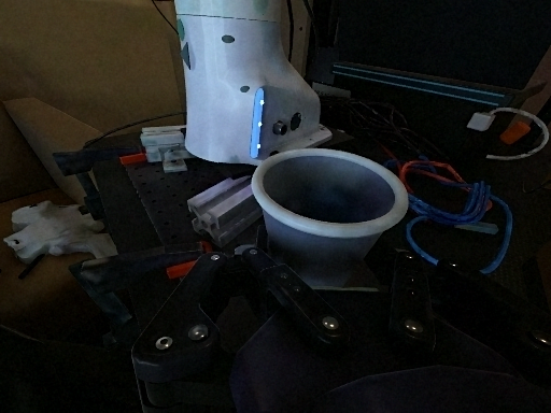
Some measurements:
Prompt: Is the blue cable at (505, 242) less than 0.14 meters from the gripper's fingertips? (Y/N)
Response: N

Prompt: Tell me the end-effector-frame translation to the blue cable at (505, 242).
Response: right by 0.252 meters / down by 0.056 meters / forward by 0.094 meters

